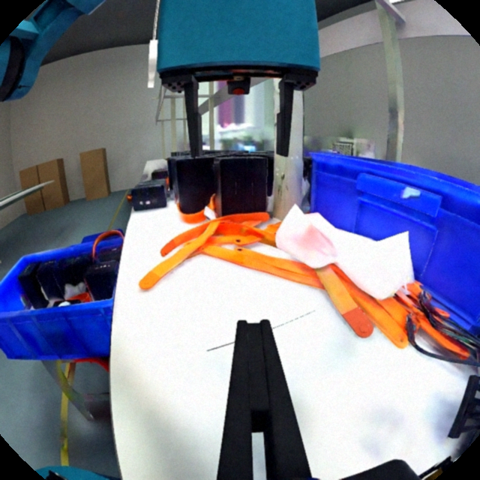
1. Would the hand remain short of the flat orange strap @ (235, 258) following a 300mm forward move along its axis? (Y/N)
N.
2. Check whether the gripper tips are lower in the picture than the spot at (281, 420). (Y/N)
N.
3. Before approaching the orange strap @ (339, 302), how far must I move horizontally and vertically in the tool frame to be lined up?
109mm right, 69mm down.
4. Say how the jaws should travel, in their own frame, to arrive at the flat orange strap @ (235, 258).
12mm left, 64mm down, 231mm forward.
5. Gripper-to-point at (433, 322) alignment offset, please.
216mm right, 70mm down.
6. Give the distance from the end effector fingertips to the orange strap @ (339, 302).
Around 172mm.
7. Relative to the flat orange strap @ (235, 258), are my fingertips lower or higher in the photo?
Lower.
